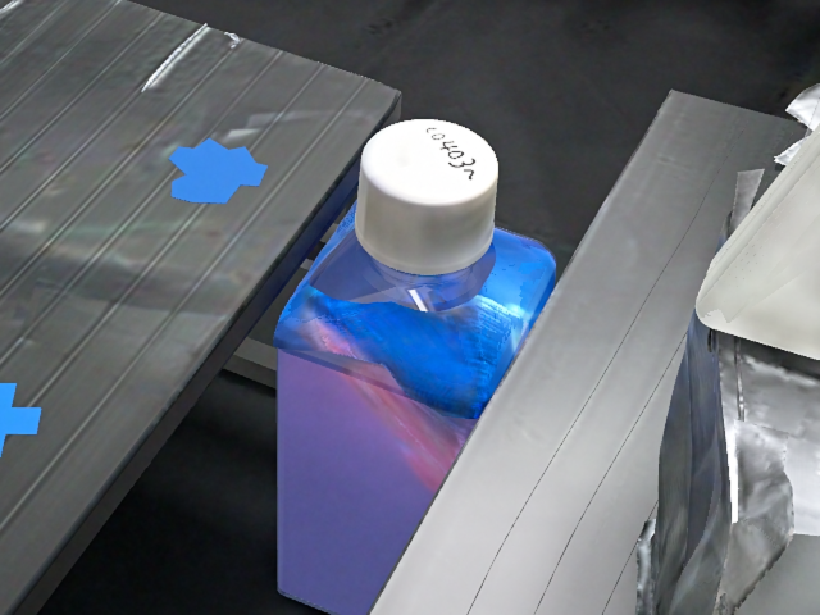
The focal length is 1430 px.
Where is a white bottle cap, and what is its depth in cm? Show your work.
Pixel: (442, 167)
Endpoints: (419, 273), (434, 120)
Span in pixels = √((434 − 419)² + (273 − 120)²) = 154 px
True span ≈ 4.5 cm
Distance from the camera = focal length × true span ÷ span in pixels = 1430 × 4.5 ÷ 154 = 41.8 cm
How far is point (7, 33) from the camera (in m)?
0.483
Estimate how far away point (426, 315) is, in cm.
40.7
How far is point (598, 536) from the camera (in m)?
0.354
